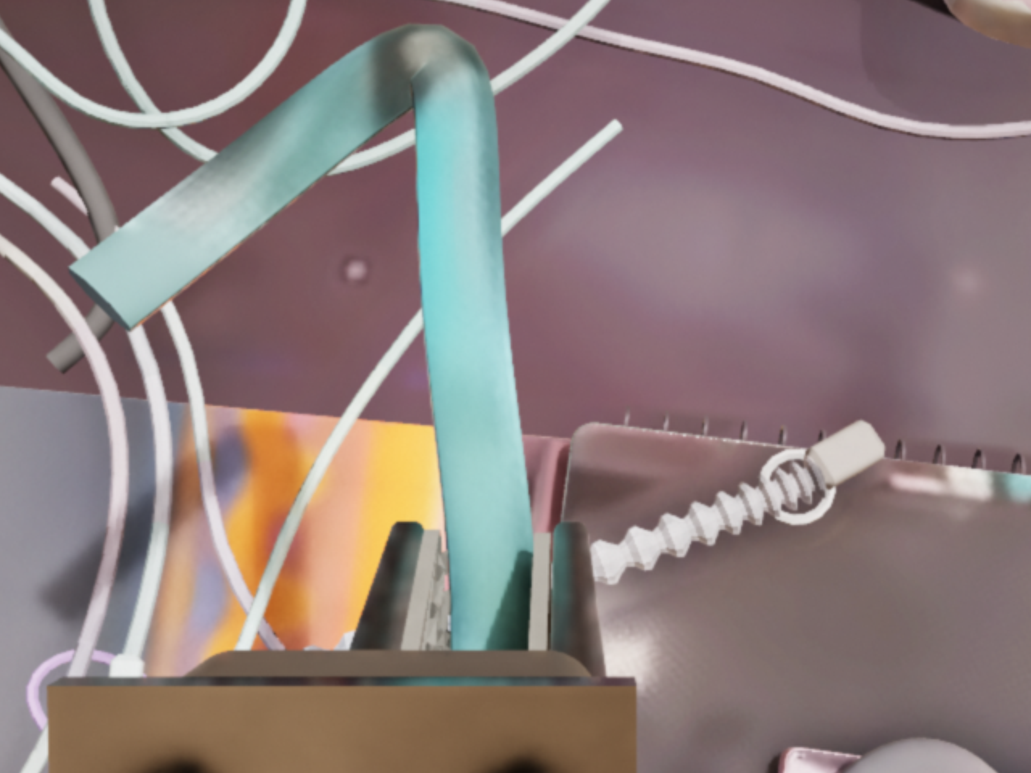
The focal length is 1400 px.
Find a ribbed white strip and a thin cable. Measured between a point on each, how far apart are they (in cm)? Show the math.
Ribbed white strip: pixel (844, 459), depth ≈ 30.4 cm
Thin cable: pixel (308, 490), depth ≈ 31.7 cm
Offset across the image ≈ 11.9 cm
Depth offset = 31.7 - 30.4 = 1.3 cm
Total distance = sqrt(offset across the image^2 + depth offset^2) = sqrt(11.9^2 + 1.3^2) = 12.0 cm
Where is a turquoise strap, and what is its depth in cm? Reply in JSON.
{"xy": [496, 524], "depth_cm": 17.8}
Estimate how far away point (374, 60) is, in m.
0.19
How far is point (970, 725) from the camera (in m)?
0.30
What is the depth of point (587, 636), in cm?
15.0
